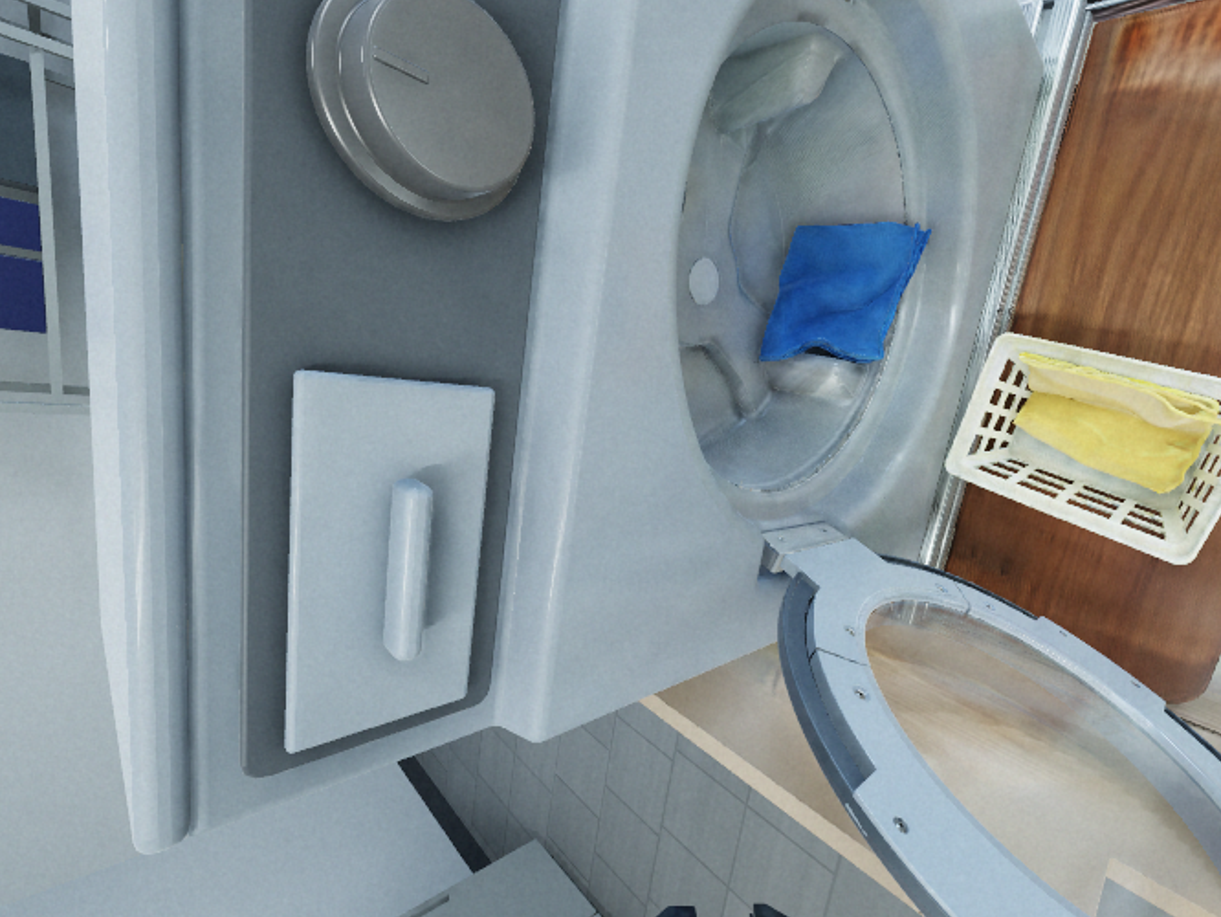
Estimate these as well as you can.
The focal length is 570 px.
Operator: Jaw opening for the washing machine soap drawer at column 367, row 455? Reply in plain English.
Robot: For the washing machine soap drawer at column 367, row 455, the width is 4.9 cm.
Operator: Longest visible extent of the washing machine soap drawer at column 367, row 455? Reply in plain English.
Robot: Tip to tip, the washing machine soap drawer at column 367, row 455 measures about 9.9 cm.
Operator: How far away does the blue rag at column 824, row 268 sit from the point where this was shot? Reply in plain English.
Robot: In camera coordinates, the blue rag at column 824, row 268 has a depth of 40.1 cm.
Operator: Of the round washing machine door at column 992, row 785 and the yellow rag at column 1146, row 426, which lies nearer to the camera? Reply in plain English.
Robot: The nearer to the camera, of the round washing machine door at column 992, row 785 and the yellow rag at column 1146, row 426, is the round washing machine door.
